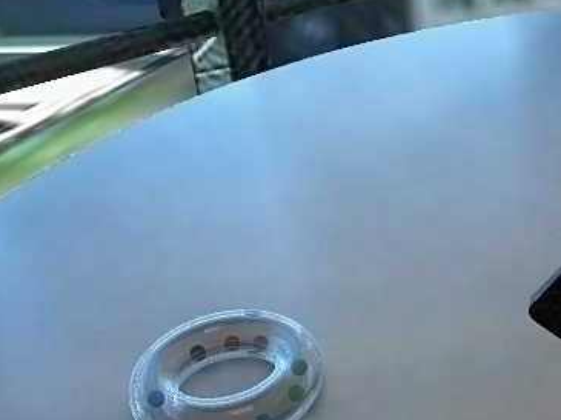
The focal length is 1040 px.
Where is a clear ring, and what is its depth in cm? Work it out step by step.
Position in the image: (294, 350)
Opposite edges: (130, 405), (322, 357)
Size in pixels = sqrt((322 - 130)**2 + (405 - 357)**2) = 198 px
Real size ~ 8.1 cm
Depth = focal length * real size / size in pixels = 1040 * 8.1 / 198 = 42.5 cm
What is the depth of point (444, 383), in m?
0.449
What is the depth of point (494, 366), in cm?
45.6
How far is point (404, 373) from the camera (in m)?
0.458
